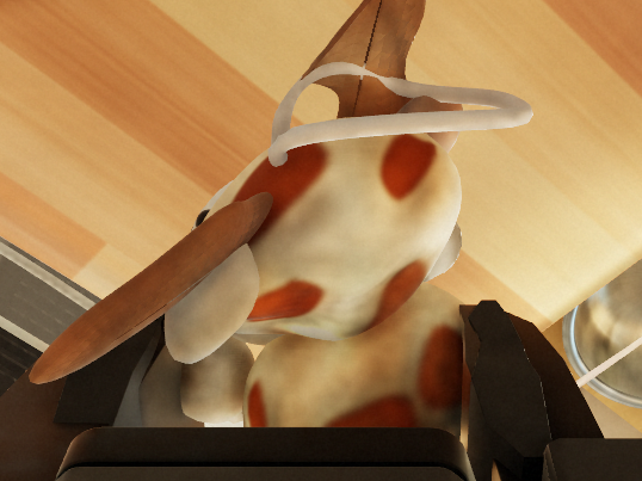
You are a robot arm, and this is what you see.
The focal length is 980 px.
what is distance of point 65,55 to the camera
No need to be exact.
About 22 centimeters
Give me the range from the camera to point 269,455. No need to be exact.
About 7 centimeters
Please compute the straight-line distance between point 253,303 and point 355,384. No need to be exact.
About 2 centimeters
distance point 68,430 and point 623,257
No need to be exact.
About 18 centimeters
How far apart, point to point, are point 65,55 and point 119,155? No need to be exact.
About 3 centimeters
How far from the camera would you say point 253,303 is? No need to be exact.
About 11 centimeters
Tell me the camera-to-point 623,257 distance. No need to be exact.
About 25 centimeters
